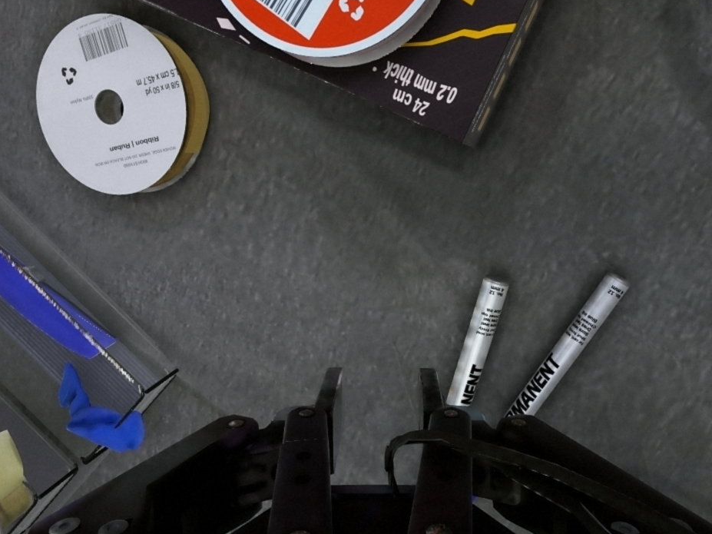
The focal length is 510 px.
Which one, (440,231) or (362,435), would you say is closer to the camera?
(440,231)

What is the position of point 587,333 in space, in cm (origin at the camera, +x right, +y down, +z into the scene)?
(12.3, 3.5, 25.9)

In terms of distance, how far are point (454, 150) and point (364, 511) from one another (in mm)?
209

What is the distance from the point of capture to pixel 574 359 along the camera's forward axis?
0.267 m

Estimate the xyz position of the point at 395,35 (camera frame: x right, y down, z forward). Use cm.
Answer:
(1.7, -9.6, 20.9)

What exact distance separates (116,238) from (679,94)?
1.115ft

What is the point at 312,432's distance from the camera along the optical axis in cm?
13.8

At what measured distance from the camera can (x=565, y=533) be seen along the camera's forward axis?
119mm

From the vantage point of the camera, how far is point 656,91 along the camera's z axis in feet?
0.794

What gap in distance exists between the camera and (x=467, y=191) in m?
0.277

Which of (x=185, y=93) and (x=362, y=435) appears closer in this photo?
(x=185, y=93)

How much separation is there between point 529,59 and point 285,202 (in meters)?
0.158

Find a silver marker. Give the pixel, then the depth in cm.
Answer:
(488,312), 27.3 cm

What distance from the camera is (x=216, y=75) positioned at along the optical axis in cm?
30.4

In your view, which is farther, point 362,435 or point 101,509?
point 362,435

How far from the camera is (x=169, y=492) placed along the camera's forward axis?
0.395ft

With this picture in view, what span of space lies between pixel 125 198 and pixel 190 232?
0.161ft

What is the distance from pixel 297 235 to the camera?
1.019 ft

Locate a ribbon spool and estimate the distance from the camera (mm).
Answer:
(149, 78), 291 mm
